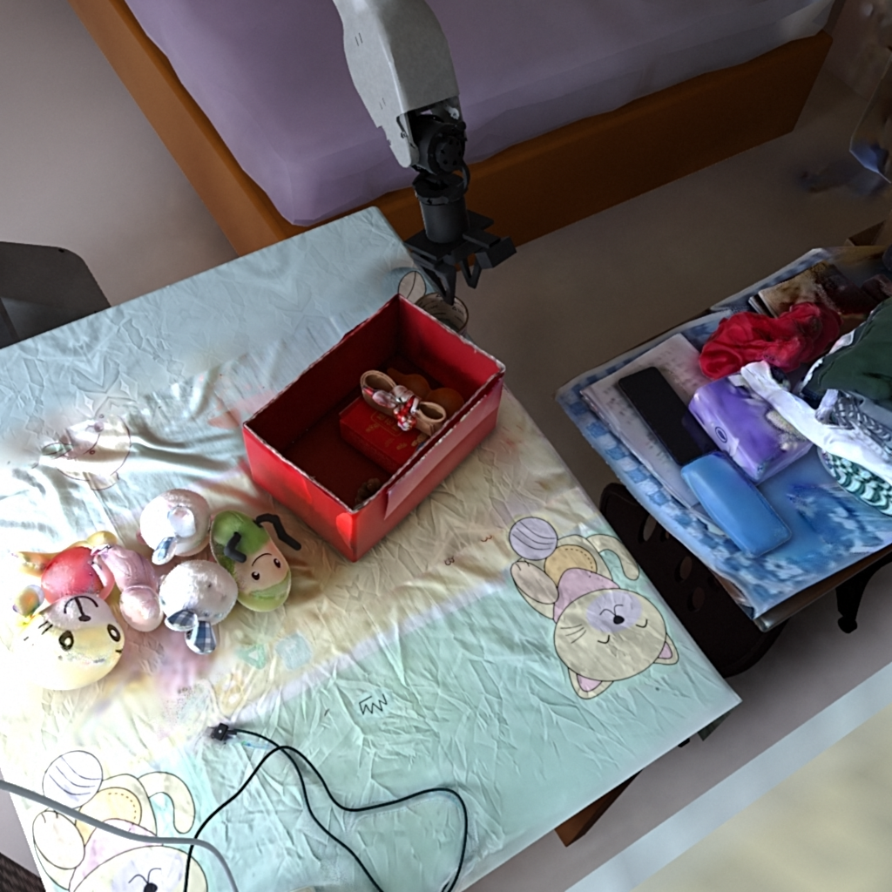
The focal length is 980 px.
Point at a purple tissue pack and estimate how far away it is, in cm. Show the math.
Position in the image: (756, 422)
Edges: (705, 385), (786, 466)
Size in pixels = √((786 − 705)² + (466 − 385)²) = 115 px
True size ≈ 14.9 cm
Distance from the camera = focal length × true size ÷ size in pixels = 980 × 14.9 ÷ 115 = 127.0 cm
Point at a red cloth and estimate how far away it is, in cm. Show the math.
Position in the image: (777, 336)
Edges: (702, 352), (839, 330)
Size in pixels = √((839 − 702)² + (352 − 330)²) = 139 px
True size ≈ 19.2 cm
Distance from the camera = focal length × true size ÷ size in pixels = 980 × 19.2 ÷ 139 = 135.4 cm
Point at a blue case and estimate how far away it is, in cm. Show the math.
Position in the image: (729, 483)
Edges: (698, 459), (771, 549)
Size in pixels = √((771 − 698)² + (549 − 459)²) = 116 px
True size ≈ 14.6 cm
Distance from the camera = focal length × true size ÷ size in pixels = 980 × 14.6 ÷ 116 = 123.3 cm
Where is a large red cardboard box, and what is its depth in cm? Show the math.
Position in the image: (332, 476)
Edges: (286, 507), (459, 334)
Size in pixels = √((459 − 286)² + (507 − 334)²) = 245 px
True size ≈ 30.5 cm
Distance from the camera = focal length × true size ÷ size in pixels = 980 × 30.5 ÷ 245 = 122.0 cm
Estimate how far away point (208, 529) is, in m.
1.121
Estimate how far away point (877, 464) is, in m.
1.216
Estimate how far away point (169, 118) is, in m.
2.429
